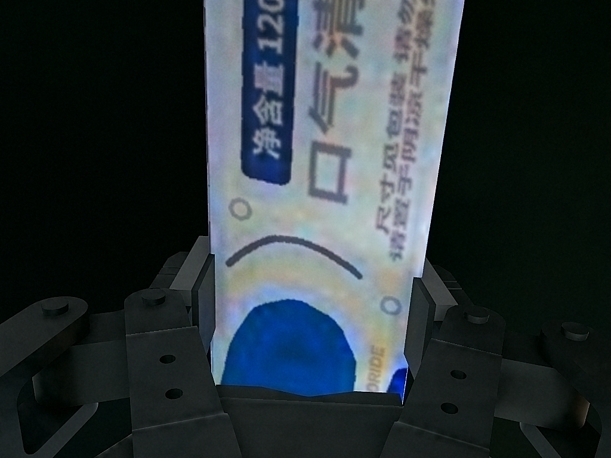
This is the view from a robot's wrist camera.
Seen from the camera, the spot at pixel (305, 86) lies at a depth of 12 cm.
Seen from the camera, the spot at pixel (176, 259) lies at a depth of 15 cm.
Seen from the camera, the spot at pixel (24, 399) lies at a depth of 24 cm.
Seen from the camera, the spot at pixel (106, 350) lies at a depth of 11 cm.
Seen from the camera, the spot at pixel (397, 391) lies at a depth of 15 cm.
